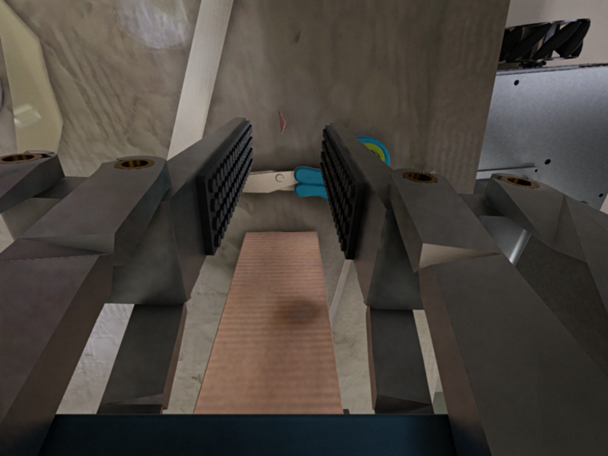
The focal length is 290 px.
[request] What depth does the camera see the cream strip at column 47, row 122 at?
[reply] approximately 7.0 in
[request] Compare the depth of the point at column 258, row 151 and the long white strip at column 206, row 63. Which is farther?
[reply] the point at column 258, row 151
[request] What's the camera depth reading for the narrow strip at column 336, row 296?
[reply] approximately 9.9 in
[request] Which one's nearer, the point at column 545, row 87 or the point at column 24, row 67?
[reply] the point at column 24, row 67
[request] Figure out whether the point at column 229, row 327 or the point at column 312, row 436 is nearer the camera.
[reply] the point at column 312, row 436
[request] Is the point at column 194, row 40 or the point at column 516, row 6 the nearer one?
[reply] the point at column 194, row 40
